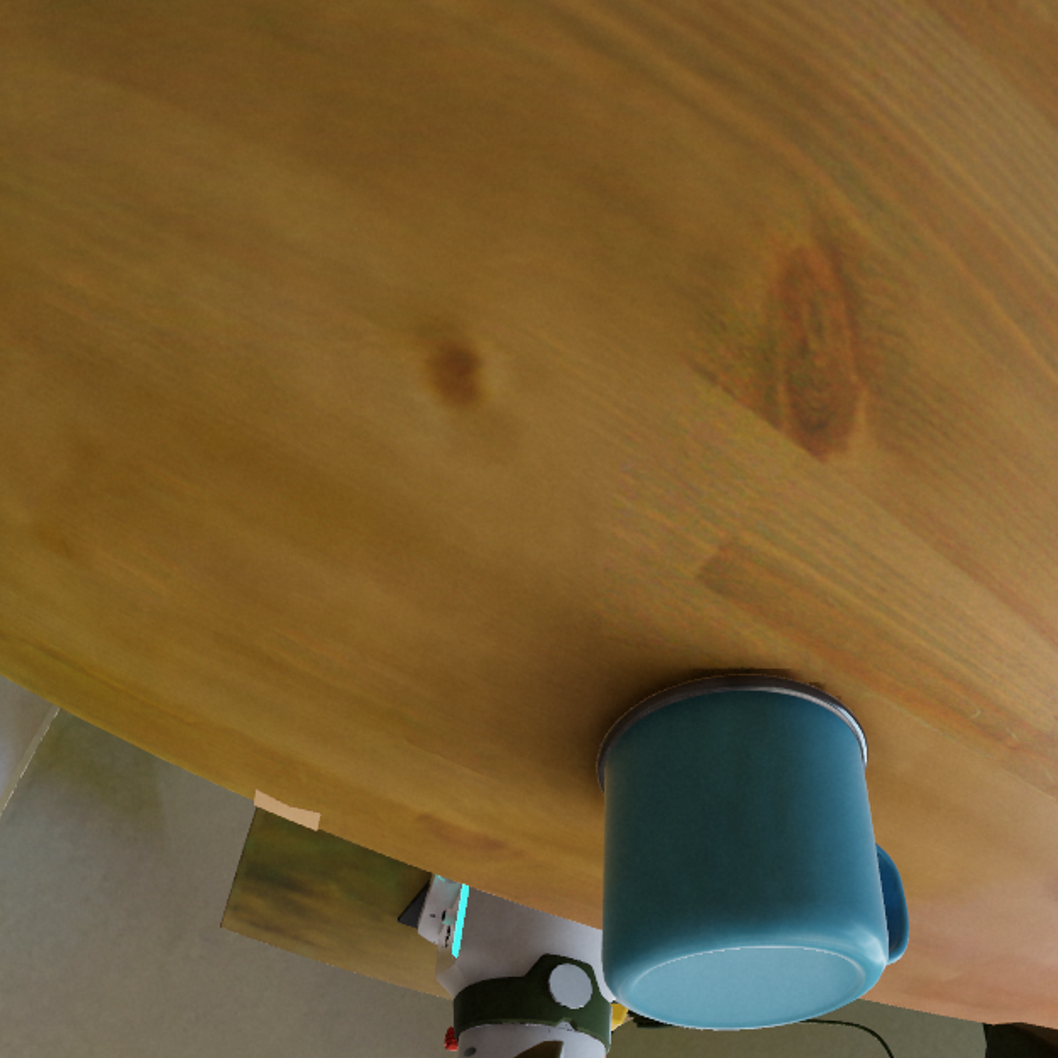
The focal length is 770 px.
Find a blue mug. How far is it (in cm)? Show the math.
Pixel: (721, 782)
Edge pixels: (602, 855), (879, 847)
Span in the image = sqrt((879 - 602)^2 + (855 - 847)^2) = 277 px
True span ≈ 7.8 cm
Depth = focal length * true span / span in the image = 770 * 7.8 / 277 = 21.7 cm
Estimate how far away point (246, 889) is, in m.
0.669
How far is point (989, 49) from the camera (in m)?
0.105
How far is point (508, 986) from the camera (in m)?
0.503
